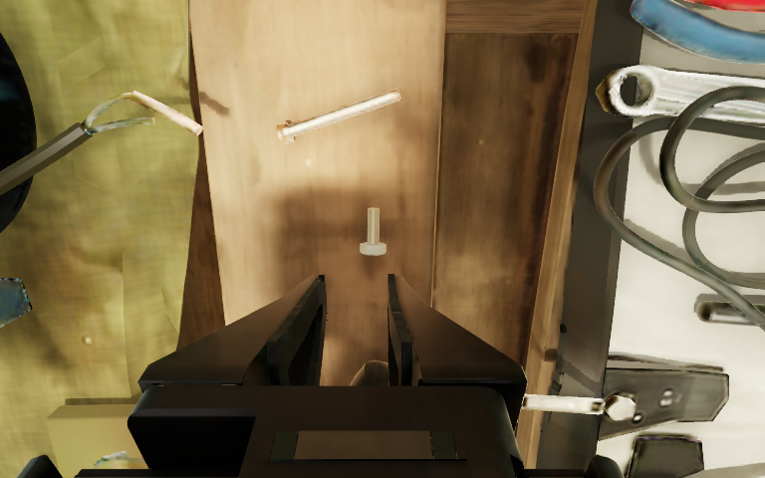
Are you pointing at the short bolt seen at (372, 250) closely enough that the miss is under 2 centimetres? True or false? true
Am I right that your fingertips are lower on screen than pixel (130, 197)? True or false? True.
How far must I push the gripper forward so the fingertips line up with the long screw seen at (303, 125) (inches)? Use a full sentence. The forward distance from the fingertips along the approach axis to the long screw seen at (303, 125) is 1.2 inches.
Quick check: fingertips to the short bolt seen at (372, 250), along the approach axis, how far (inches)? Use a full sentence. The forward offset of the short bolt seen at (372, 250) from the gripper's fingertips along the approach axis is 0.6 inches.
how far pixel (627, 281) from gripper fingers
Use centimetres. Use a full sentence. The straight-line distance between the gripper tips and pixel (627, 281) is 11.0 centimetres.
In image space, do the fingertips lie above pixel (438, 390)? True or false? True.
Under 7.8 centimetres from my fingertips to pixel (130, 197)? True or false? false
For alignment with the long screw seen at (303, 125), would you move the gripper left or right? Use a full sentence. Relative to the end effector, the long screw seen at (303, 125) falls on the left.
